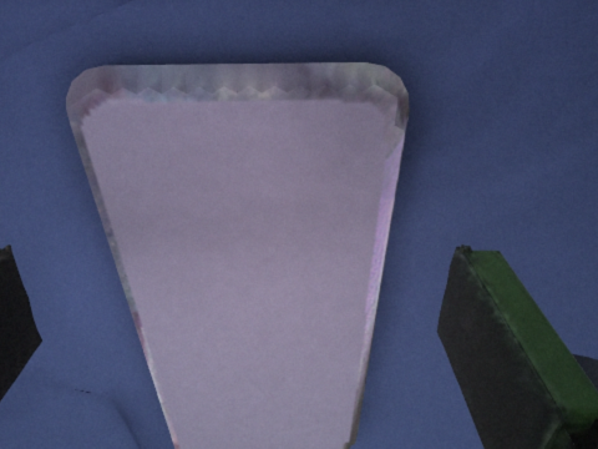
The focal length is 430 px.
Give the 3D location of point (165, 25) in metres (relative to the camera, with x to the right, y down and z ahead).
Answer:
(-0.029, -0.044, 0.094)

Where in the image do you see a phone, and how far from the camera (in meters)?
(293,205), 0.107 meters

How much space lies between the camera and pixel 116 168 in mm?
100

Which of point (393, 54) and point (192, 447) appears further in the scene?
point (192, 447)

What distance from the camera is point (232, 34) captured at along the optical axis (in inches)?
3.75

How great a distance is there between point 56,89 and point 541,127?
11.7cm

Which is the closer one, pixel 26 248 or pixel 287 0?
pixel 287 0

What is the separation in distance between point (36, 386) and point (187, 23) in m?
0.15

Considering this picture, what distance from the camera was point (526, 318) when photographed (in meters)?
0.07

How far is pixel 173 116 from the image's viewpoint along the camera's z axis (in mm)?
93

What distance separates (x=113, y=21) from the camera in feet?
0.30

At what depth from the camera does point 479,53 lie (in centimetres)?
9.8

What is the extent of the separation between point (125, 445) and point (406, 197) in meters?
0.16

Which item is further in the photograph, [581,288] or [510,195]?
[581,288]

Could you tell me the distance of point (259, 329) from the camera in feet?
0.44

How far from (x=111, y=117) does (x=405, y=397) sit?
0.499ft

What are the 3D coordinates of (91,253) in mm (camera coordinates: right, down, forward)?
(-63, 9, 129)

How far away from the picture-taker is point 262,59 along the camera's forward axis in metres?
0.10
